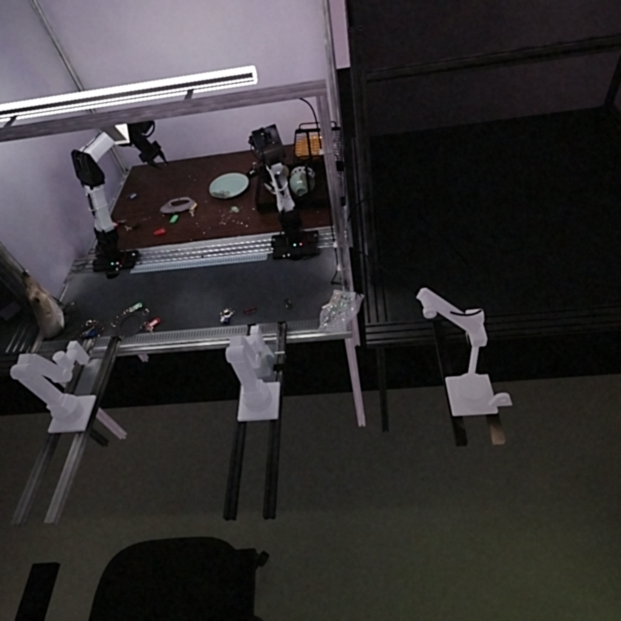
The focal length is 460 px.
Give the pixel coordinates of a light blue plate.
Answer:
(240,182)

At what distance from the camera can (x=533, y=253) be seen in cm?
171.0

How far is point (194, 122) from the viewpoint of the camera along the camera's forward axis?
2383 mm

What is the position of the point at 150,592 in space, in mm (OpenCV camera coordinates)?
(-495, 868, 1431)

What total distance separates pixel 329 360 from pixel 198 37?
1.649 meters

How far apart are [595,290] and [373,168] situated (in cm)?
110.3

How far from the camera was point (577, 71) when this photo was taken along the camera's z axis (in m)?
2.164

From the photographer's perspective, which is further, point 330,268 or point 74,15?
point 74,15

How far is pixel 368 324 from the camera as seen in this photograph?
1.620 meters

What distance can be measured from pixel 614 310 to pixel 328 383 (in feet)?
4.264

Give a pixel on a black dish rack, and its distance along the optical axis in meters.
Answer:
(310, 204), 2.050 meters

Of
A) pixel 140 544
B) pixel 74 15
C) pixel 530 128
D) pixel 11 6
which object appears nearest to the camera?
pixel 140 544

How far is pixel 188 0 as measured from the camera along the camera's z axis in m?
1.964

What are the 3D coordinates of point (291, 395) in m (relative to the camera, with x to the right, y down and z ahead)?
(-0.097, 0.433, 2.360)

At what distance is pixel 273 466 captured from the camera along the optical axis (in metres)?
1.313

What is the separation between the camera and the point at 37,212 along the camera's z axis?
6.222 feet

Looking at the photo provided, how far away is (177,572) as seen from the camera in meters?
1.455

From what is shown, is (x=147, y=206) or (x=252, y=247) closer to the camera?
(x=252, y=247)

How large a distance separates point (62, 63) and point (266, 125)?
38.30 inches
